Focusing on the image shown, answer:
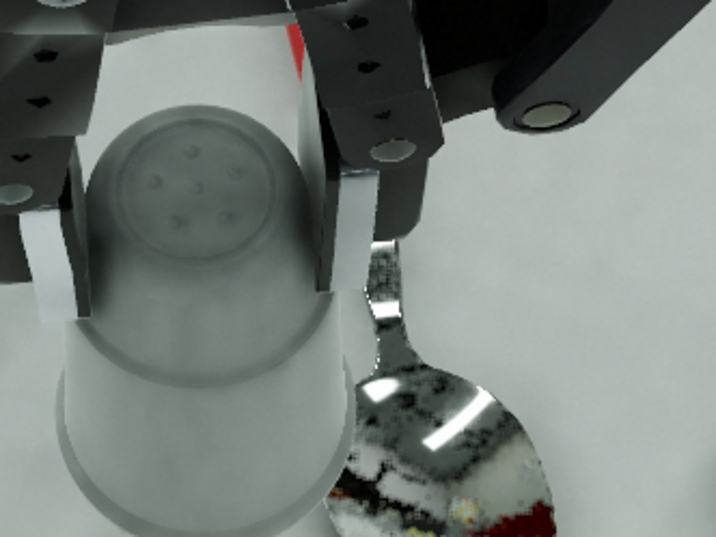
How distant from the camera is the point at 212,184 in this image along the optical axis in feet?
1.145

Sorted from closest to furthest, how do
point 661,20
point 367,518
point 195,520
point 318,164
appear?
point 661,20, point 318,164, point 195,520, point 367,518

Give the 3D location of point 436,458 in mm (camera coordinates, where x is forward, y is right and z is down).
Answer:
(481, 14, 33)

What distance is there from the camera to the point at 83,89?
0.291 meters

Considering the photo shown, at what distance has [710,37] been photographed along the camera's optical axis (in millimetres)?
522

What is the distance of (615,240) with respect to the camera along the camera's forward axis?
1.651 feet

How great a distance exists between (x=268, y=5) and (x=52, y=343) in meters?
0.209

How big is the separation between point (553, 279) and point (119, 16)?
22.1 centimetres

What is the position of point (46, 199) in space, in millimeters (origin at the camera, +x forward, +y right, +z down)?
(323, -37, -8)

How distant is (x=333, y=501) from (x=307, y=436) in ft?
0.268

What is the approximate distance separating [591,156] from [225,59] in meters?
0.071

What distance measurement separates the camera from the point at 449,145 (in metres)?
0.510

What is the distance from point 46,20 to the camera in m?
0.273

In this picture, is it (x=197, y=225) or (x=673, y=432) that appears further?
(x=673, y=432)

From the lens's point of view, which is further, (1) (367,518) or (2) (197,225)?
(1) (367,518)

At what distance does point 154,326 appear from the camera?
352mm

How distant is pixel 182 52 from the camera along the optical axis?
517 mm
